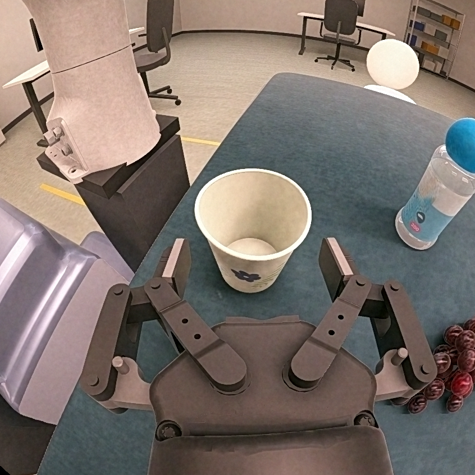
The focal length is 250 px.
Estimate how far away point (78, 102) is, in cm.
22.0
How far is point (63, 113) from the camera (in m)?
0.224
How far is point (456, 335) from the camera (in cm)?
13.0
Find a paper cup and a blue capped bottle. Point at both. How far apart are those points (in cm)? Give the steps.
Paper cup: at (249, 232), depth ≈ 22.6 cm
Blue capped bottle: at (425, 209), depth ≈ 19.2 cm
Gap across the image ≈ 17.1 cm
Depth gap = 22.6 - 19.2 = 3.4 cm
Total distance = √(gap across the image² + depth gap²) = √(17.1² + 3.4²) = 17.4 cm
